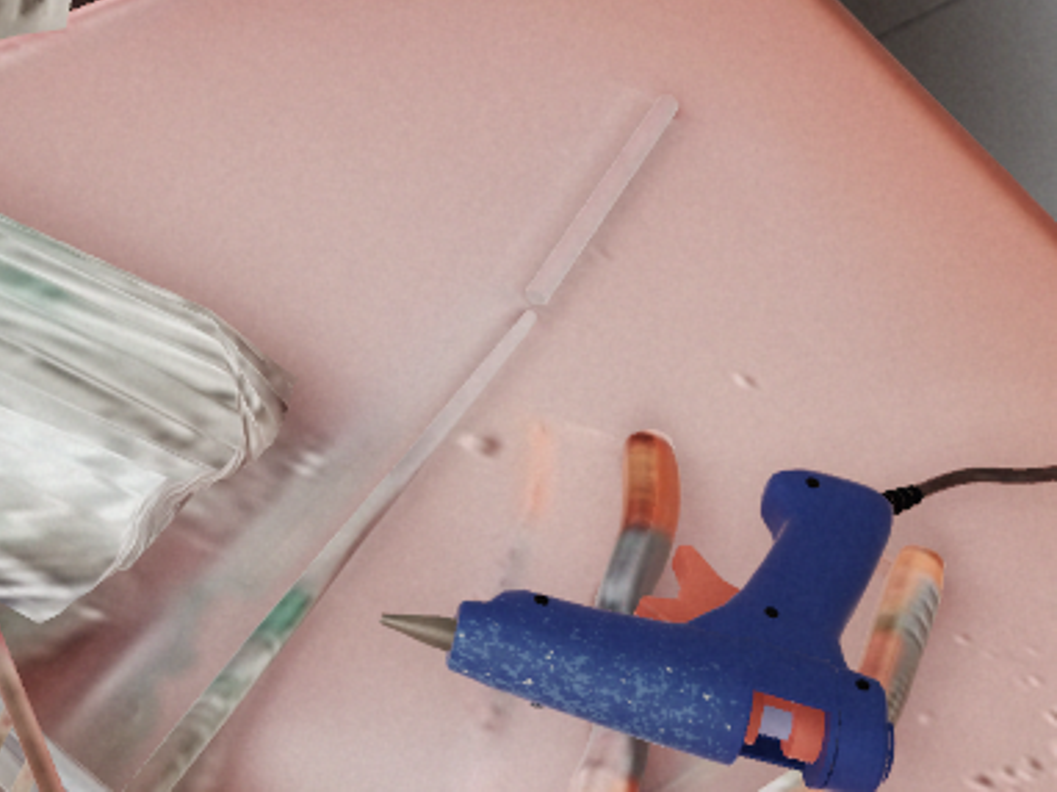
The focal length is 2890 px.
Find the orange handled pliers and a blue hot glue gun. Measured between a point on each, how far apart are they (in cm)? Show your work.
Orange handled pliers: pixel (637, 563), depth ≈ 74.6 cm
Blue hot glue gun: pixel (729, 666), depth ≈ 69.8 cm
Gap across the image ≈ 2.6 cm
Depth gap = 74.6 - 69.8 = 4.8 cm
Total distance = √(gap across the image² + depth gap²) = √(2.6² + 4.8²) = 5.5 cm
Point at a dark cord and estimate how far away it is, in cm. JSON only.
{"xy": [1019, 472], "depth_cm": 79.1}
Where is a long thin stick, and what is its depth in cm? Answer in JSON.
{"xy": [264, 638], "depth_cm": 71.7}
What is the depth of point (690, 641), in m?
0.703
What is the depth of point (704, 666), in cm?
69.6
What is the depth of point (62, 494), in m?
0.690
